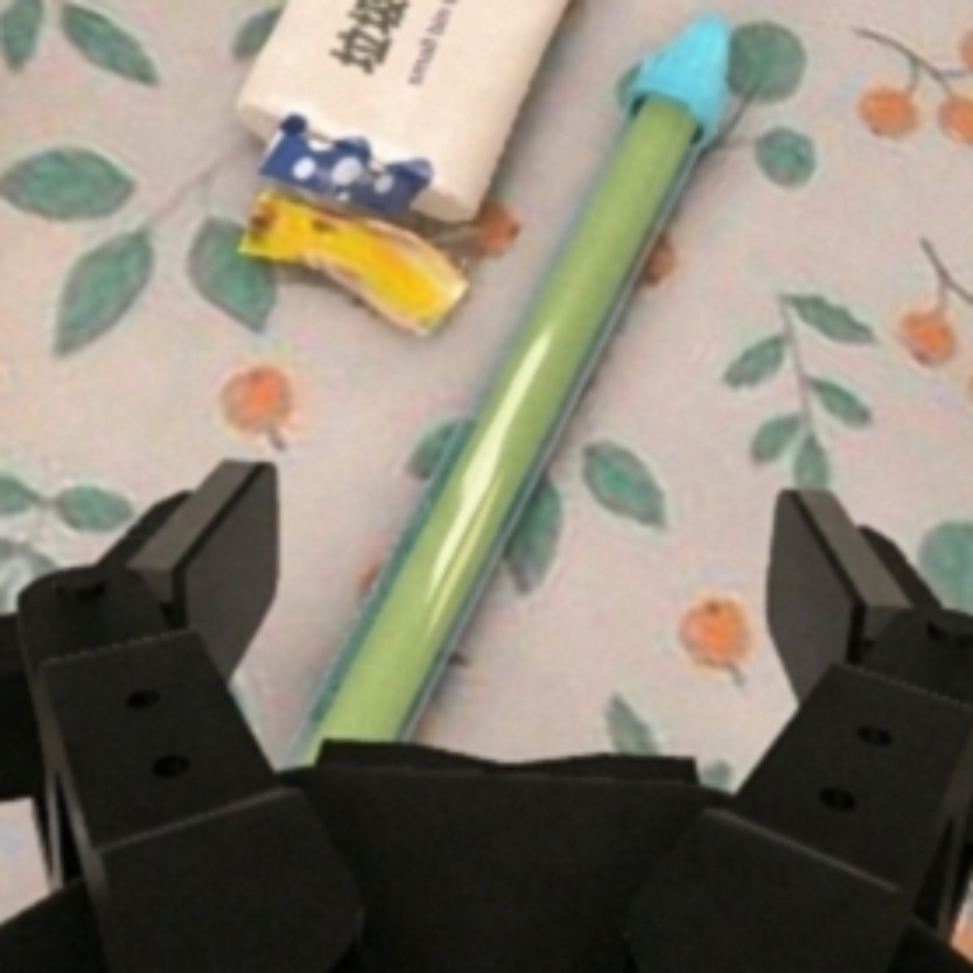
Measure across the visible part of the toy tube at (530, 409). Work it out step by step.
Actual size: about 2.8 cm
Edges: (480, 383), (563, 426)
Size in the image = sqrt((563 - 480)^2 + (426 - 383)^2) = 93 px
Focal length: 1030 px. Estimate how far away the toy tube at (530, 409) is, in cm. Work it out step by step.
Distance from the camera = focal length * actual size / size in the image = 1030 * 2.8 / 93 = 31.0 cm
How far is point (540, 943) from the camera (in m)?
0.065
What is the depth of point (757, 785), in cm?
7.2
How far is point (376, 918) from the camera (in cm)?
6.7
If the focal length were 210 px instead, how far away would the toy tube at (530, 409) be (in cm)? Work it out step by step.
Distance from the camera = focal length * actual size / size in the image = 210 * 2.8 / 93 = 6.3 cm
